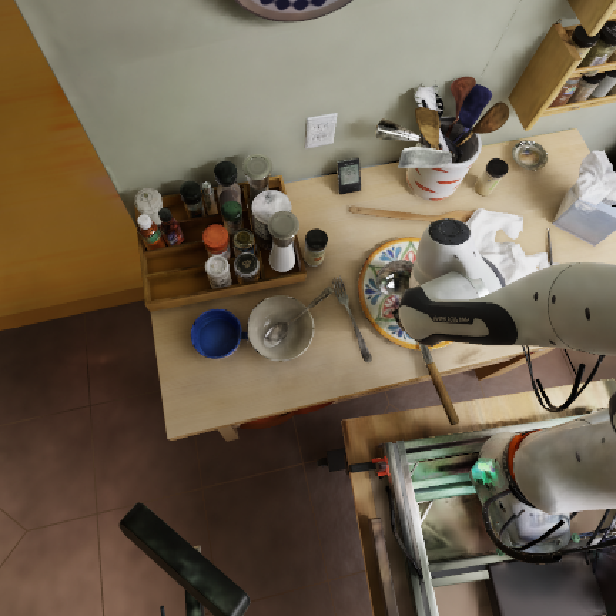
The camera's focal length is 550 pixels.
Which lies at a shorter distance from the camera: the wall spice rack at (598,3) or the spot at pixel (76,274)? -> The wall spice rack at (598,3).
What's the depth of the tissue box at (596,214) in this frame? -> Around 1.25 metres.
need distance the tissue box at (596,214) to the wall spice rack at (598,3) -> Around 0.50 metres.
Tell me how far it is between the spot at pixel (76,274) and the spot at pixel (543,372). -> Around 1.90 metres.
